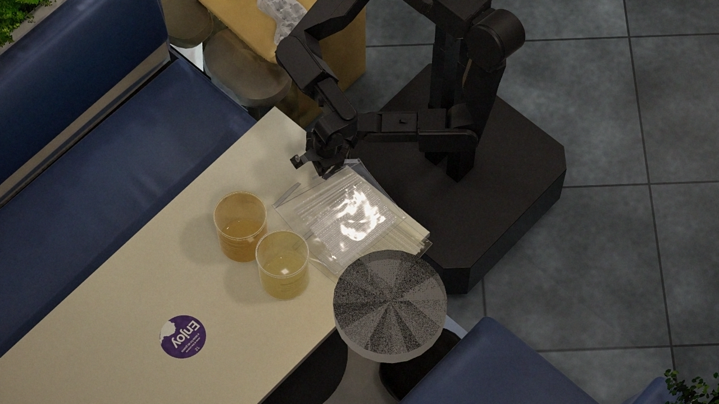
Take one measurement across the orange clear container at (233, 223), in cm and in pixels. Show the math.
Actual size ≈ 20.6 cm
Edge pixels: (238, 190), (243, 262)
Size in pixels = √((243 - 238)² + (262 - 190)²) = 72 px
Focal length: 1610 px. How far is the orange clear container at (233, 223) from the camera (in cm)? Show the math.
Distance = focal length × actual size / size in pixels = 1610 × 20.6 / 72 = 460.6 cm
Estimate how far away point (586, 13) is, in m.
5.858
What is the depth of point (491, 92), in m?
4.329
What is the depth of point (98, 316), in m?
4.370
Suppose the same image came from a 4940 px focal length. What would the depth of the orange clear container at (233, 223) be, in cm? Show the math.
Distance = focal length × actual size / size in pixels = 4940 × 20.6 / 72 = 1413.4 cm
